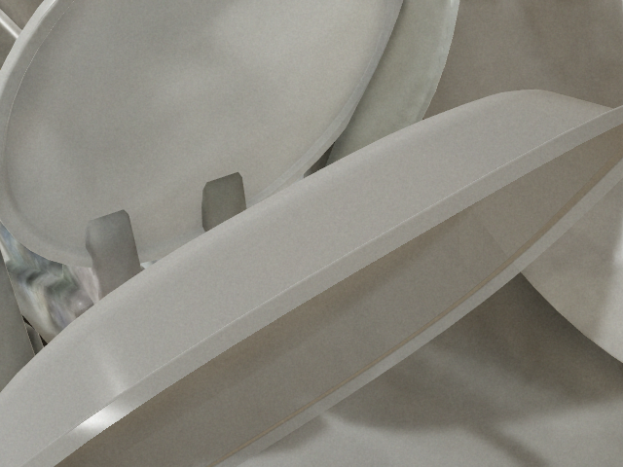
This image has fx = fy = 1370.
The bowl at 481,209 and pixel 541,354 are 7.9 cm apart.
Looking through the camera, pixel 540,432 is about 42.4 cm away.
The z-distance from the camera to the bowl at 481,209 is 38.8 cm.
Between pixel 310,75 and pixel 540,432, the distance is 13.2 cm.
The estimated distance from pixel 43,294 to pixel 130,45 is 12.0 cm.
